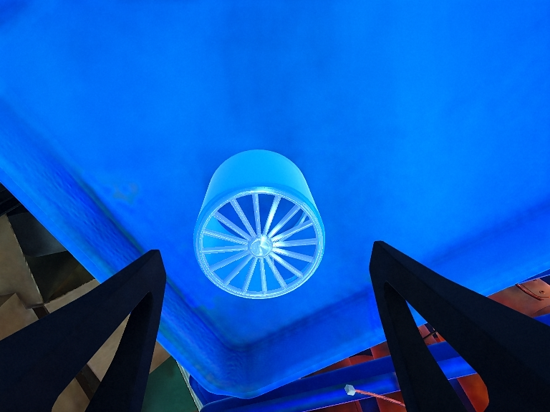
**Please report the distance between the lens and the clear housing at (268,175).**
Approximately 0.131 metres.

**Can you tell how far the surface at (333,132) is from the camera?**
Approximately 0.168 metres.

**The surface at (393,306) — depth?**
Approximately 0.105 metres.

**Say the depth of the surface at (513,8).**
Approximately 0.149 metres.

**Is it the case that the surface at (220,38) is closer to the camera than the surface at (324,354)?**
Yes.

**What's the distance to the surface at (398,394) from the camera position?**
Approximately 0.208 metres.

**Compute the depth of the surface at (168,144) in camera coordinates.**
Approximately 0.166 metres.

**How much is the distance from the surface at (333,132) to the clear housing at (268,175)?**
Approximately 0.055 metres.

